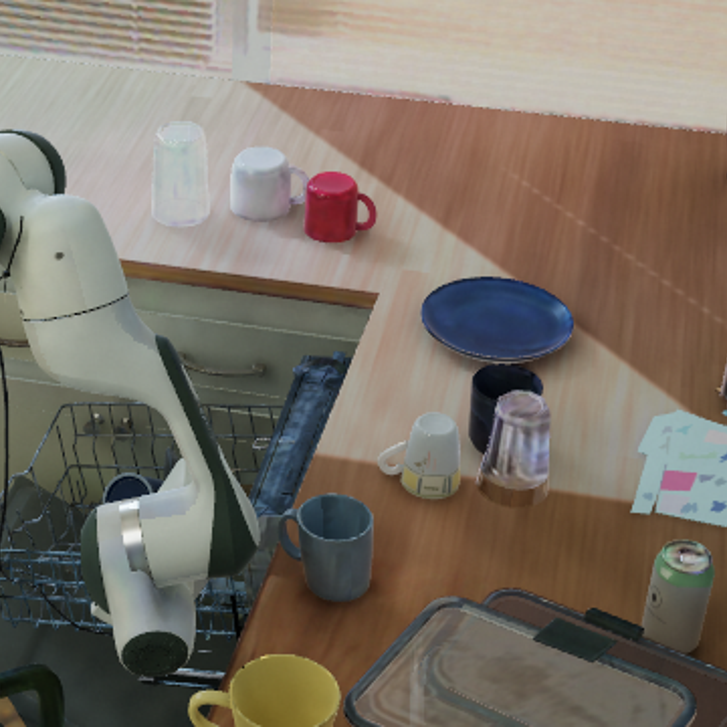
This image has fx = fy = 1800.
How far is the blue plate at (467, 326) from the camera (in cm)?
247.9
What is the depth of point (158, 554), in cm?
181.1
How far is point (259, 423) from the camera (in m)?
2.785
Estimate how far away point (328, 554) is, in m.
1.993
